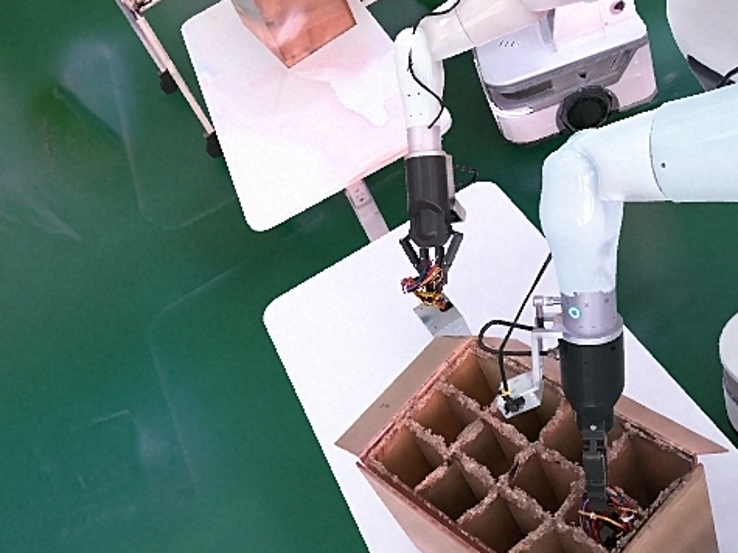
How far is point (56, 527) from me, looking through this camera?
2.58 m
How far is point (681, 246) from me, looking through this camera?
2.44 m
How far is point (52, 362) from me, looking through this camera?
3.07 m
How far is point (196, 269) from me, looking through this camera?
3.11 m
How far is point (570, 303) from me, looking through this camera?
0.97 m
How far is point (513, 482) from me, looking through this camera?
1.25 m
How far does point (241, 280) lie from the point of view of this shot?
2.99 m
